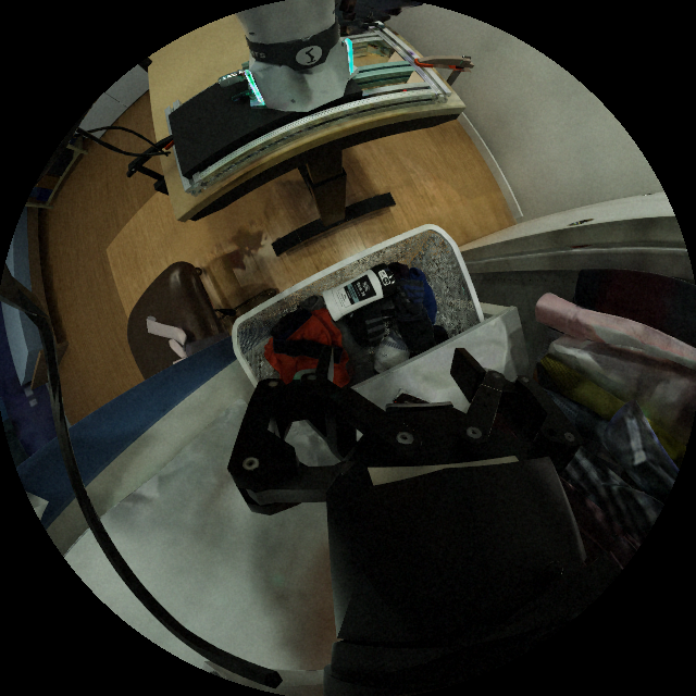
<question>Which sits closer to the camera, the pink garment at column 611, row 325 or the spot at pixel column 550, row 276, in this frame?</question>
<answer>the pink garment at column 611, row 325</answer>
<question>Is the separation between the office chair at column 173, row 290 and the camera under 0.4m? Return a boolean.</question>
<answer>false</answer>
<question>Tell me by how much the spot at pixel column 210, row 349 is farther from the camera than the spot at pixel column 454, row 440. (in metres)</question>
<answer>0.32m</answer>
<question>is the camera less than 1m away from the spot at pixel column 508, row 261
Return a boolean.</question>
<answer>true</answer>
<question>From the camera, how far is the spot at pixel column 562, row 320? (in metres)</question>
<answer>0.23m</answer>
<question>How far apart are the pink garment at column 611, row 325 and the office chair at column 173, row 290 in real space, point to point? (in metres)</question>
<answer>1.11m</answer>
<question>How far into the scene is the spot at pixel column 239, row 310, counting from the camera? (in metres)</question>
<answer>1.21m</answer>
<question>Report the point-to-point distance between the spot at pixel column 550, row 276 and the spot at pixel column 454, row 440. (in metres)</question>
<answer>0.61m</answer>
